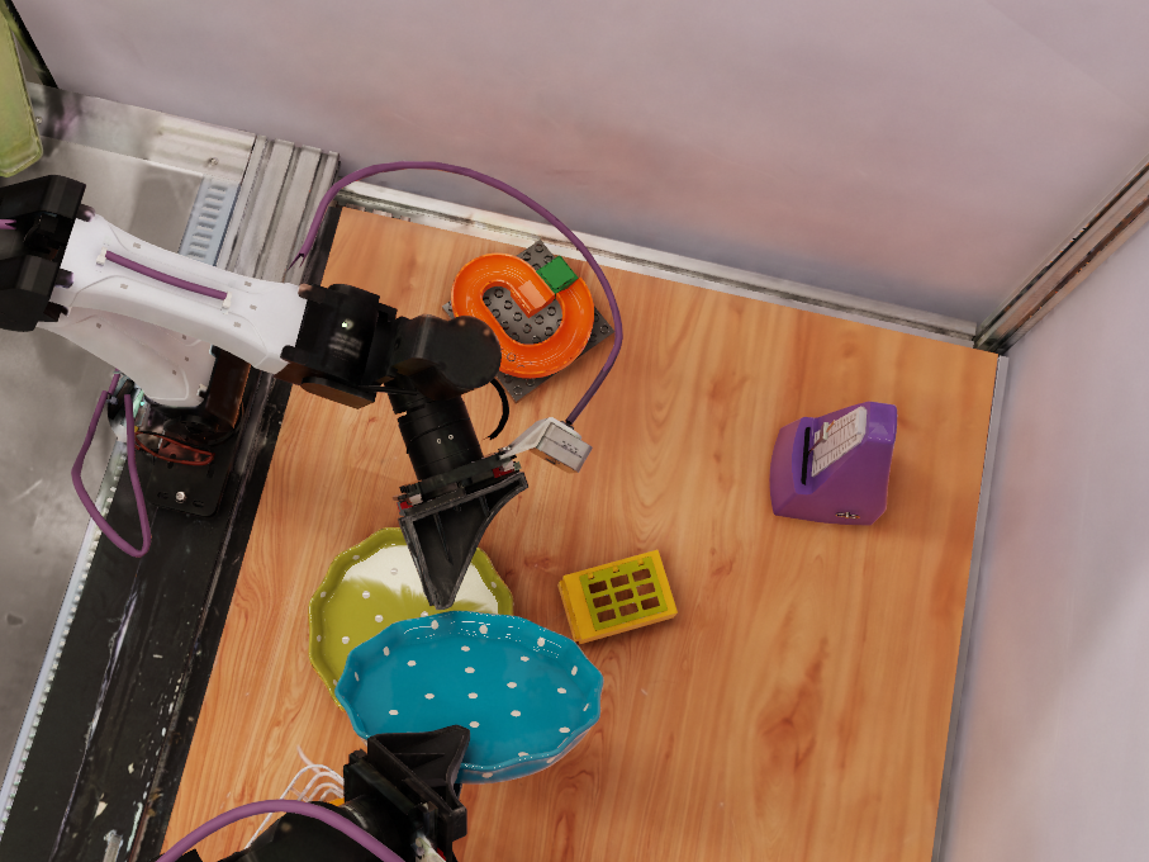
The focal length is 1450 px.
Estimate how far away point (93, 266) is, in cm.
104.5
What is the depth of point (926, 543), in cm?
145.1
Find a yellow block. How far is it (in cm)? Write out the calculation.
Location: (579, 587)
Edge pixels: (565, 611), (668, 582)
Apparent size = √((668 − 565)² + (611 − 582)²) = 107 px
Physical size ≈ 10.4 cm
Distance from the camera = focal length × physical size ÷ apparent size = 1450 × 10.4 ÷ 107 = 140.9 cm
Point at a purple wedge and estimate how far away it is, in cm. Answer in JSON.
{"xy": [843, 483], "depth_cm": 135.7}
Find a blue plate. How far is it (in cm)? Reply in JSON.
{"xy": [381, 688], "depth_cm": 109.1}
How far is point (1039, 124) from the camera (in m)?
1.192
